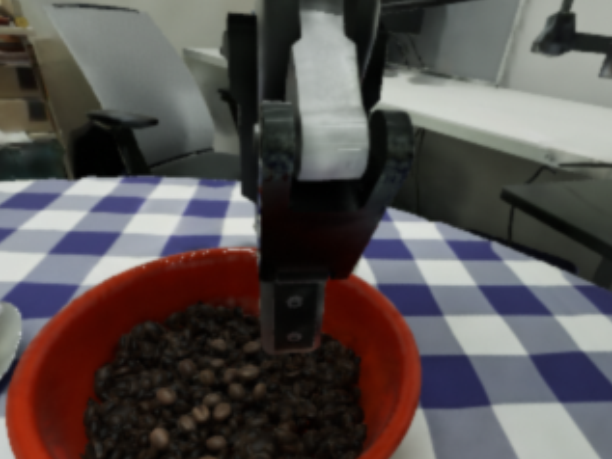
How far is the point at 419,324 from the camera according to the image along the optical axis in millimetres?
278

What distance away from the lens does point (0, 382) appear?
219 mm

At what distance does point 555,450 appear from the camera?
19.3cm

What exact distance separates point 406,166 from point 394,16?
186.0 cm

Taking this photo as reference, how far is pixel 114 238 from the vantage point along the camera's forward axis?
36.7 centimetres

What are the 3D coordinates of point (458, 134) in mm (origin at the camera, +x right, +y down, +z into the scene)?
(346, -210, 908)

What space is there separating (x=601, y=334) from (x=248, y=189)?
295mm

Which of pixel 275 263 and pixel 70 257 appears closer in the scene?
pixel 275 263

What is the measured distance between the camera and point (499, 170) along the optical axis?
1654 millimetres

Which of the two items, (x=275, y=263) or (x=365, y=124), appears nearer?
(x=365, y=124)

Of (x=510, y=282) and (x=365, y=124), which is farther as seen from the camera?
(x=510, y=282)

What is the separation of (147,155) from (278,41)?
60.40 inches

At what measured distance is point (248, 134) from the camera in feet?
0.343

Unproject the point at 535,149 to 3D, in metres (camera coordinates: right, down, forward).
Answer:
(0.449, -0.153, 0.777)

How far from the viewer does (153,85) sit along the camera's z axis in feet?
5.091

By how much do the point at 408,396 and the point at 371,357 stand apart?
0.174 ft

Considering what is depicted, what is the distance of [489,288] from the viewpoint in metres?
0.325

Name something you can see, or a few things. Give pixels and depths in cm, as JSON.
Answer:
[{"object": "desk chair", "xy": [130, 51], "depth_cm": 151.5}]
